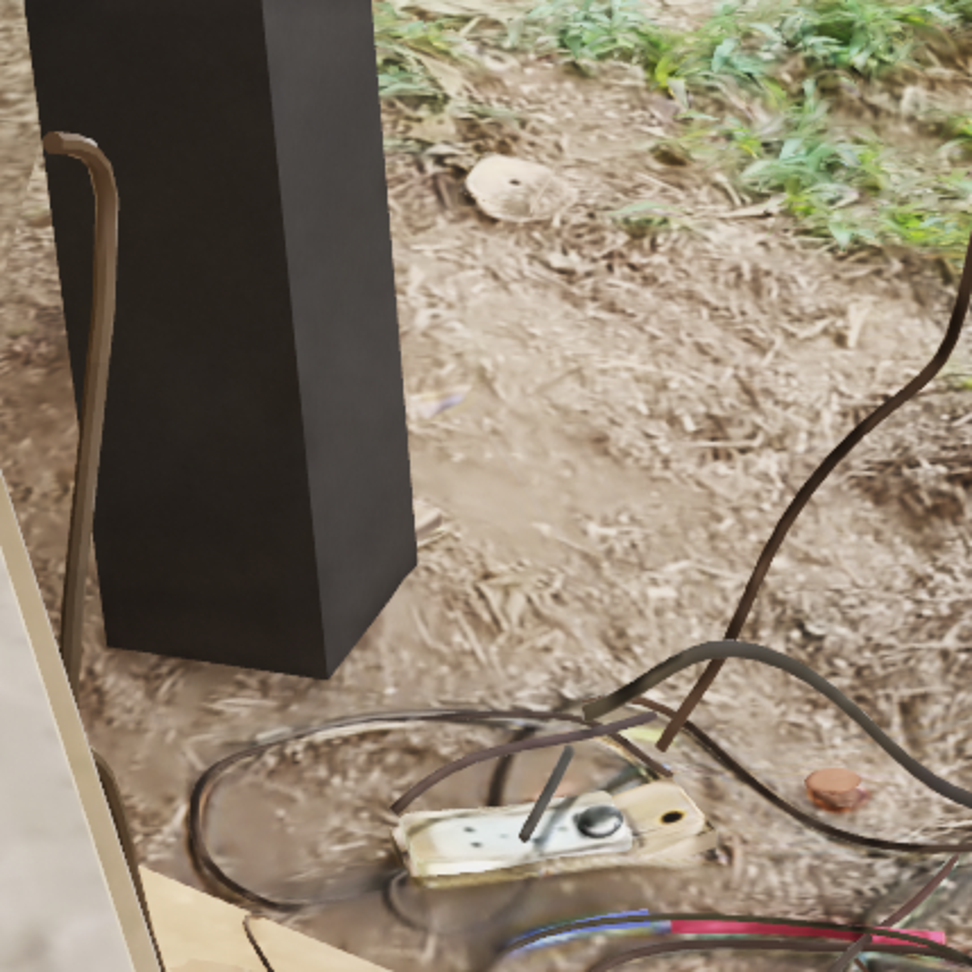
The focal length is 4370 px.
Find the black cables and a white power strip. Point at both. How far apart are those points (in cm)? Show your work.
Black cables: at (911, 939), depth ≈ 237.0 cm
White power strip: at (483, 846), depth ≈ 241.8 cm
Gap across the image ≈ 24.5 cm
Depth gap = 241.8 - 237.0 = 4.8 cm
Total distance = √(gap across the image² + depth gap²) = √(24.5² + 4.8²) = 25.0 cm
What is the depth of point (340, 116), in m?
2.448
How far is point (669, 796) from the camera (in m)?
2.484
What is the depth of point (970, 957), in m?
2.348
